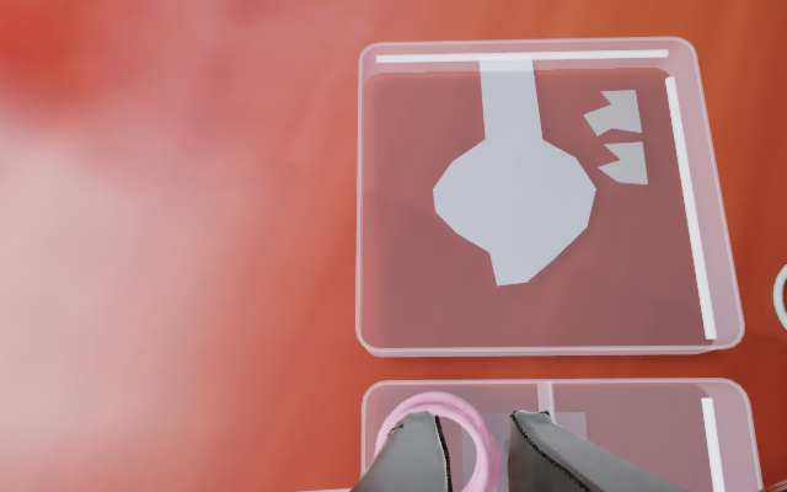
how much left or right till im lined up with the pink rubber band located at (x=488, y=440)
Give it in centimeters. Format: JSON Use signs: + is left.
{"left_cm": -0.7}

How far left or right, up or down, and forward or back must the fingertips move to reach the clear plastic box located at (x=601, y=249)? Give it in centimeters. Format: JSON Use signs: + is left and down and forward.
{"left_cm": -3.2, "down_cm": -1.5, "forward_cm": 4.8}

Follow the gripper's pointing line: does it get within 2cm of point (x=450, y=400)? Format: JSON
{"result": true}

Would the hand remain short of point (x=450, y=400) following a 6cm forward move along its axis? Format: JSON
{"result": false}

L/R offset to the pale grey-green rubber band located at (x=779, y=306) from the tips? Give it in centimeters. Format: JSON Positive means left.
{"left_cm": -6.6}

